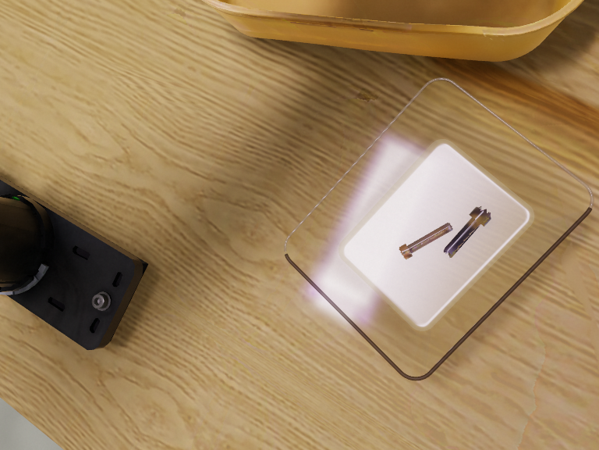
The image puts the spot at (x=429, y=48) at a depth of 32.7 cm.
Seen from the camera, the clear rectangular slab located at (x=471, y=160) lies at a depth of 33.5 cm.
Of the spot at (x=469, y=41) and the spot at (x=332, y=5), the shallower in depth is the spot at (x=469, y=41).
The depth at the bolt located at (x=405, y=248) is 33.3 cm.
